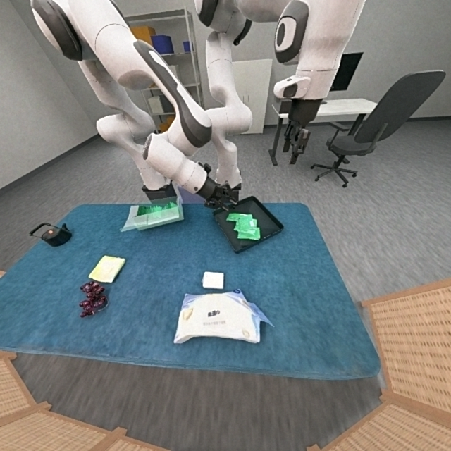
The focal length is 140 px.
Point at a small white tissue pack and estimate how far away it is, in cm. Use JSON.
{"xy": [208, 282], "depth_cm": 51.4}
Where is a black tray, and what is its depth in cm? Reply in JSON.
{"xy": [241, 245], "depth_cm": 62.3}
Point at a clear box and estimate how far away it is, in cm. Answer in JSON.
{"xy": [163, 215], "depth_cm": 62.8}
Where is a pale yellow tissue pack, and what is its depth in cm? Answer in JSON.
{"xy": [108, 274], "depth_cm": 55.2}
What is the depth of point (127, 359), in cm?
40.8
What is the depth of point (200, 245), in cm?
64.1
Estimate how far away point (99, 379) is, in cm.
89.4
